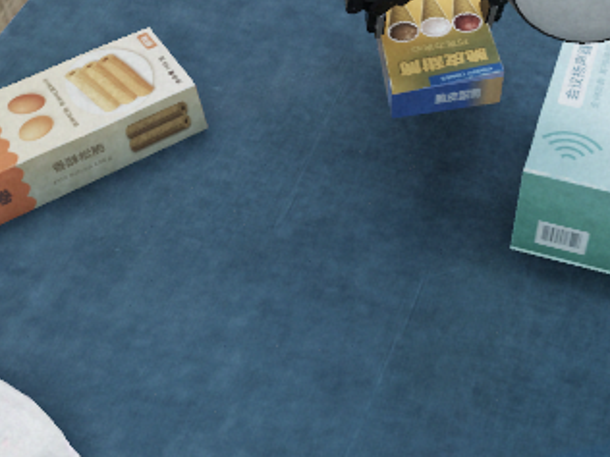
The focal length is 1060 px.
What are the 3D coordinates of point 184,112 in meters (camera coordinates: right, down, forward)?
(-0.100, -0.096, 0.888)

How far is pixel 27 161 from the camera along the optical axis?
834 millimetres

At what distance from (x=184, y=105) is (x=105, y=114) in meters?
0.07

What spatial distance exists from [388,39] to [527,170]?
162mm

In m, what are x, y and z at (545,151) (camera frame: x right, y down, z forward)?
(0.174, -0.056, 0.757)

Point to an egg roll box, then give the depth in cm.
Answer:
(4, 139), 84.7 cm

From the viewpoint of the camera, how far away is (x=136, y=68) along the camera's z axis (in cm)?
88.9

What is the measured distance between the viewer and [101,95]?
2.859 feet

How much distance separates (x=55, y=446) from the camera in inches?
28.25

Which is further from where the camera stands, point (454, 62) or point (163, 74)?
point (163, 74)

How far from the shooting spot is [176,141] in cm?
90.6

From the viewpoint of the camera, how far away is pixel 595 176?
739 mm

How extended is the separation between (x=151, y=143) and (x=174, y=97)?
0.05 meters

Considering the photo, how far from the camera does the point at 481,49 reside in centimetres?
80.7

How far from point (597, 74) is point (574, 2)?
285 millimetres

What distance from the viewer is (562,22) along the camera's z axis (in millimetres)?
548
